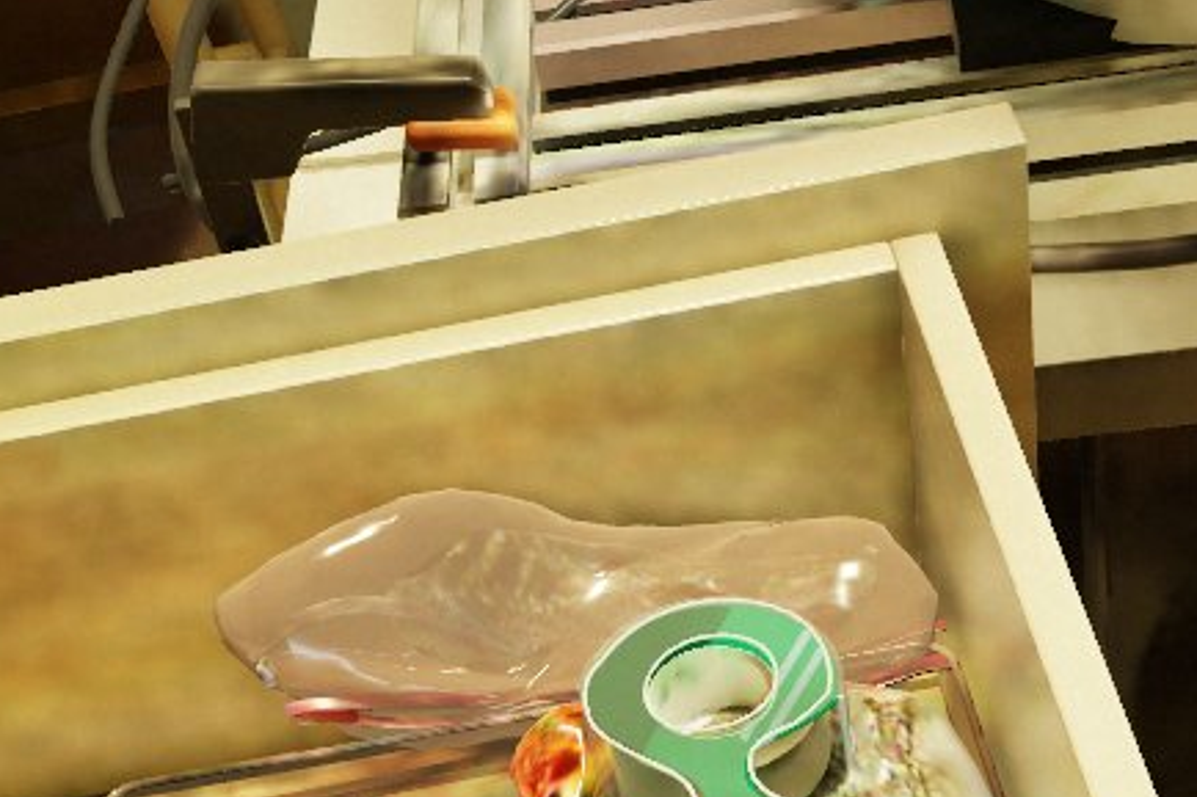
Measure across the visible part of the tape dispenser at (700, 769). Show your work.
Actual size: about 6.2 cm
Edge pixels: (601, 785), (854, 745)
Size in the image = sqrt((854 - 601)^2 + (785 - 745)^2) = 256 px
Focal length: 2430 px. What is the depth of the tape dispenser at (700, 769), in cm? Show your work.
Distance = focal length * actual size / size in the image = 2430 * 6.2 / 256 = 58.9 cm
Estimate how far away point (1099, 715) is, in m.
0.489
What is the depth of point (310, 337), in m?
0.624
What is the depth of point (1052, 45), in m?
0.737
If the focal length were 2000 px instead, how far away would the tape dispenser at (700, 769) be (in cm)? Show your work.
Distance = focal length * actual size / size in the image = 2000 * 6.2 / 256 = 48.4 cm
